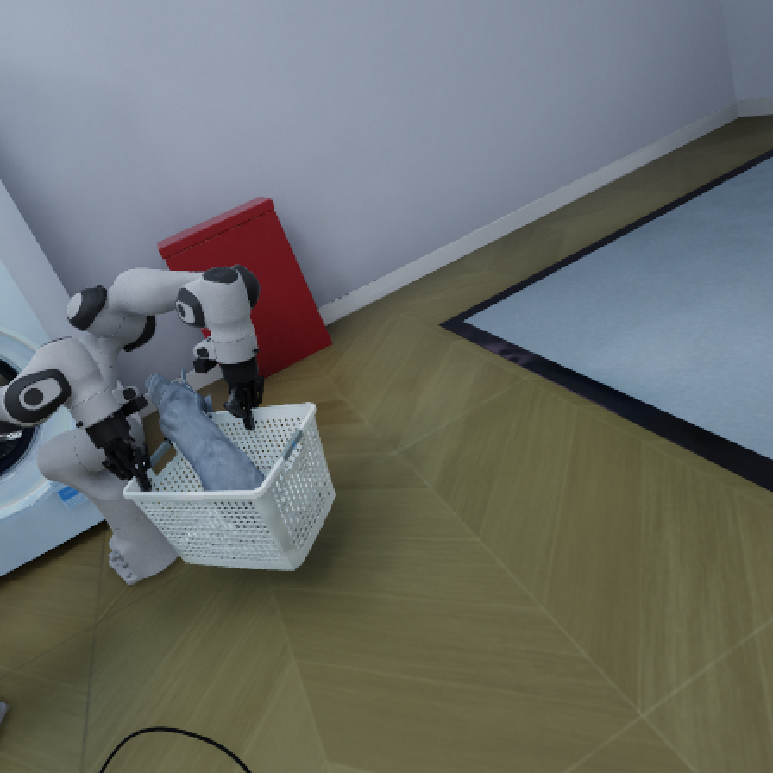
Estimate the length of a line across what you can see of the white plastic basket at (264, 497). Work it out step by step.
True size ≈ 38.7 cm
Edge pixels: (134, 502), (332, 483)
Apparent size = √((332 - 134)² + (502 - 483)²) = 199 px
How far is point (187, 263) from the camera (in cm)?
205.7
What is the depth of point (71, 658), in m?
1.27
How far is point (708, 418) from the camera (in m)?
1.18
